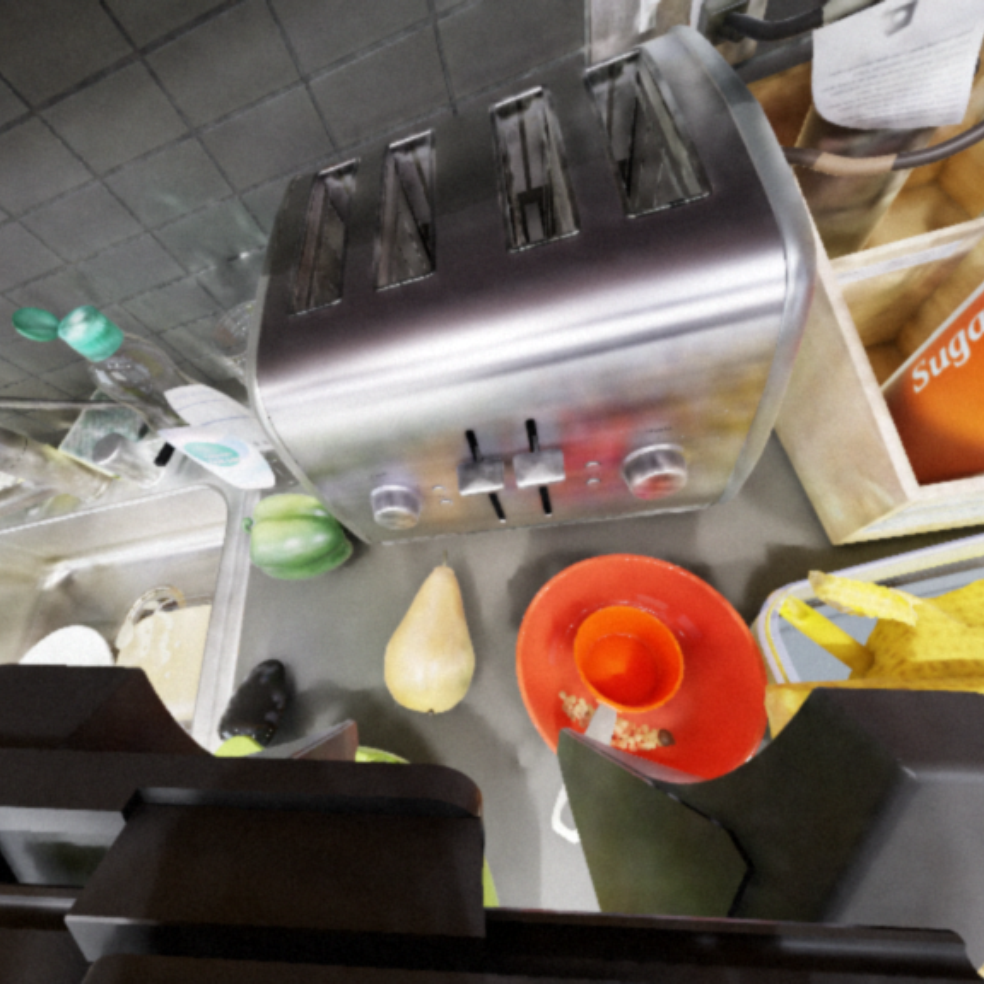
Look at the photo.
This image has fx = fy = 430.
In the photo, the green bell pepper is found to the left of the gripper.
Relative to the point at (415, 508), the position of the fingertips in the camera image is lower.
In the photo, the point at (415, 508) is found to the left of the gripper.
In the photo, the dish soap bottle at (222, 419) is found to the left of the gripper.
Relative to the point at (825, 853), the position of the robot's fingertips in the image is higher.
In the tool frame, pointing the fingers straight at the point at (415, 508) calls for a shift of 2.8 cm left and 1.4 cm up.
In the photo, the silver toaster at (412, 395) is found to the left of the gripper.
